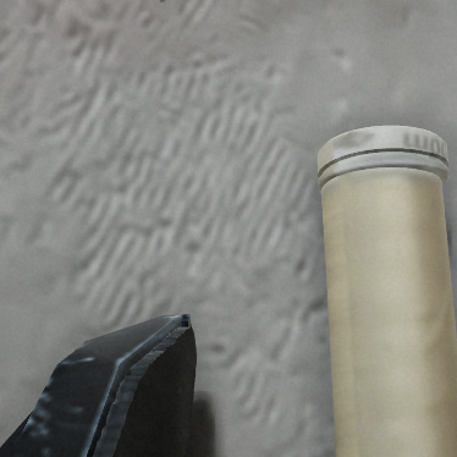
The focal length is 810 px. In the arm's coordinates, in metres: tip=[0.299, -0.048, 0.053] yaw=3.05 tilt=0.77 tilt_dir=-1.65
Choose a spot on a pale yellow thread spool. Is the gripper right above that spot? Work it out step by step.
Pale yellow thread spool: pixel (386, 176)
Going straight down, the gripper lands at: (393, 321)
Offset right in the picture ≈ -0.002 m
Offset up in the picture ≈ 0.017 m
Picture right, in the arm's axes = (cos(yaw), sin(yaw)) = (cos(3.05), sin(3.05)) = (-0.996, 0.091)
Picture up, in the arm's axes = (-sin(yaw), cos(yaw)) = (-0.091, -0.996)
Move = offset right · picture right + offset up · picture up = -0.002 · (-0.996, 0.091) + 0.017 · (-0.091, -0.996) = (0.000, -0.017) m
New position = tip + move = (0.299, -0.048) + (0.000, -0.017) = (0.299, -0.065) m
Distance to move = √(0.000² + (-0.017)²) = 0.017 m
Lined up (within 0.02 m)? 0.017 < 0.02, so yes
